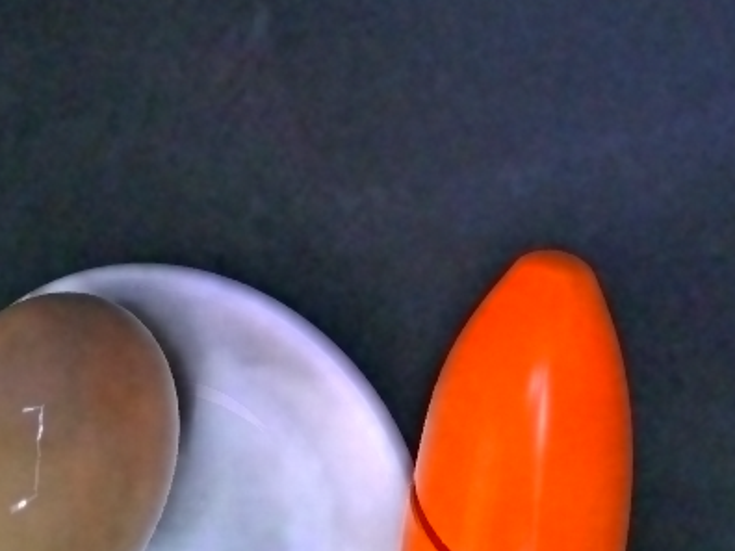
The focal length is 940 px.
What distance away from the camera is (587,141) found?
0.151 metres

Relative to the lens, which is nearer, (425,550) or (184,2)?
(425,550)

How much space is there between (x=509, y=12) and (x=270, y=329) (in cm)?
6.7

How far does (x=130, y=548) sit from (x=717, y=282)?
0.105 m

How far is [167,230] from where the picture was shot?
17.7 cm

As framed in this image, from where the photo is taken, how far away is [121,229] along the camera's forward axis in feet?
0.591

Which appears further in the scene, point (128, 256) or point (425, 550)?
point (128, 256)

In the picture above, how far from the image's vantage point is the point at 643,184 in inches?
5.91

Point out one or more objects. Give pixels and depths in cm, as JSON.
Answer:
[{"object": "orange carrot", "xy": [505, 533], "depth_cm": 13.4}]

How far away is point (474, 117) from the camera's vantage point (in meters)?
0.156

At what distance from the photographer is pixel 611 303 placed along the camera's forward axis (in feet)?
0.513

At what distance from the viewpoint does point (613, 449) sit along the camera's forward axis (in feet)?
0.446

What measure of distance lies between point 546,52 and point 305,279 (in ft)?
0.194

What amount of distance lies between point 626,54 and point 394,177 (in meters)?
0.044

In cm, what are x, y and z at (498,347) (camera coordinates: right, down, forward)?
(1.9, 1.0, 13.6)

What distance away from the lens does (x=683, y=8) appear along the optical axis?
14.1 cm

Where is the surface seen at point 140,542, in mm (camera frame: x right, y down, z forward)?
(-37, 43, 162)
